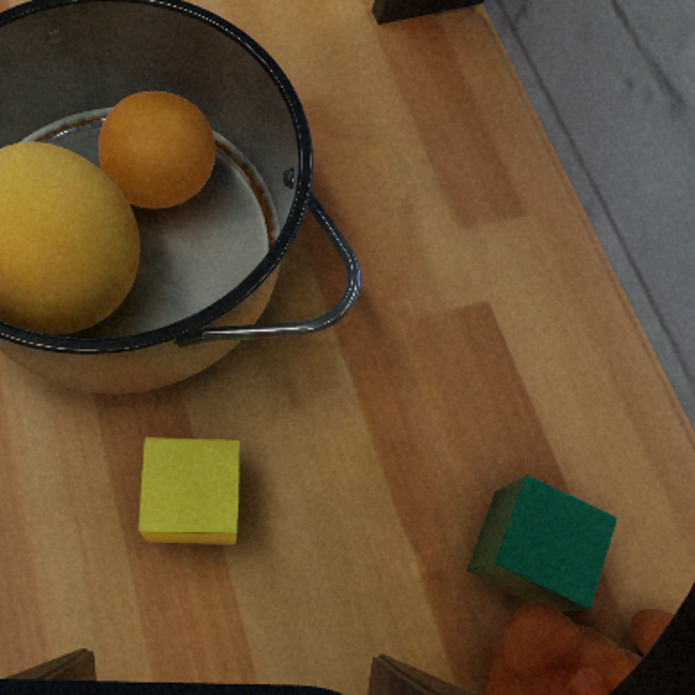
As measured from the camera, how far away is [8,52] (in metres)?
0.248

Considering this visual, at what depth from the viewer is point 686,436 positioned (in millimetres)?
295

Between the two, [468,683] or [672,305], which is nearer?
[468,683]

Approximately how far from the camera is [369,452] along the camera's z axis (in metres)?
0.274

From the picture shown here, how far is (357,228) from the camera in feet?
0.995

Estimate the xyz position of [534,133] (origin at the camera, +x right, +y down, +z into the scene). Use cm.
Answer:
(7.6, -8.9, 33.2)

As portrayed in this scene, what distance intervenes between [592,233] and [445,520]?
0.130 metres

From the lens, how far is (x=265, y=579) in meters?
0.253

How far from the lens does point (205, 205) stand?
0.967 feet

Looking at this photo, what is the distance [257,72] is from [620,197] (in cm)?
14.2

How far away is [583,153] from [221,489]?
193 mm

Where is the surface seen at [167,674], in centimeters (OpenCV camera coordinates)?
(-5.7, 10.1, 23.9)

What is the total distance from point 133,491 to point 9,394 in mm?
56

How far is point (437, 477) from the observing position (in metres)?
0.275

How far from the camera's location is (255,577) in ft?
0.830
